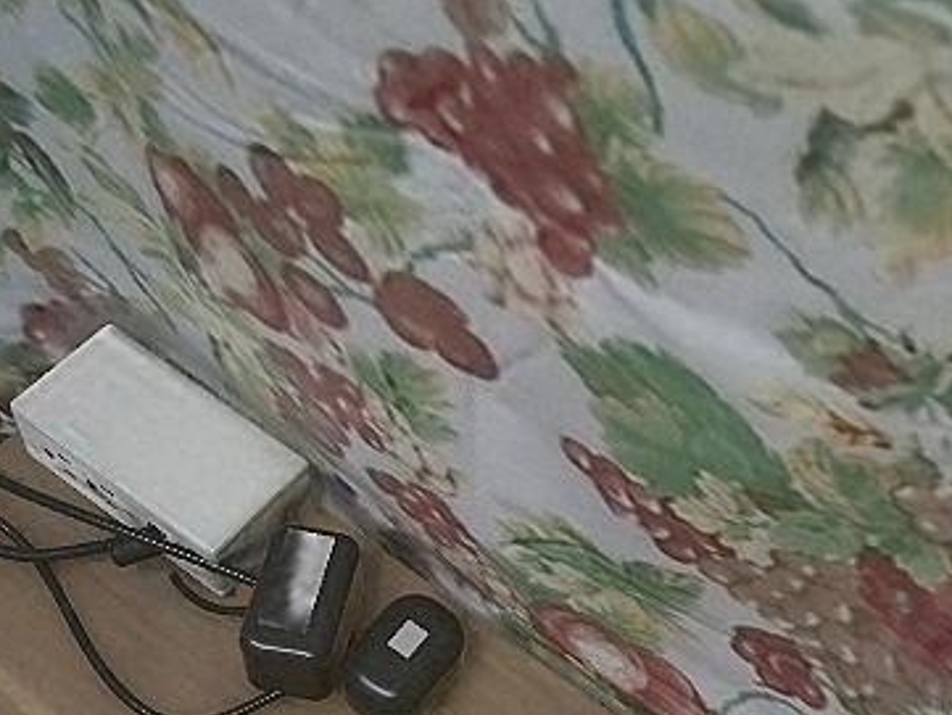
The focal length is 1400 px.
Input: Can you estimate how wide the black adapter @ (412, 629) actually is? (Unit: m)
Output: around 0.046 m
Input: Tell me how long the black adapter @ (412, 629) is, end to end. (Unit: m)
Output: around 0.065 m
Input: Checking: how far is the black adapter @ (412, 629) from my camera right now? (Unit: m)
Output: around 0.663 m
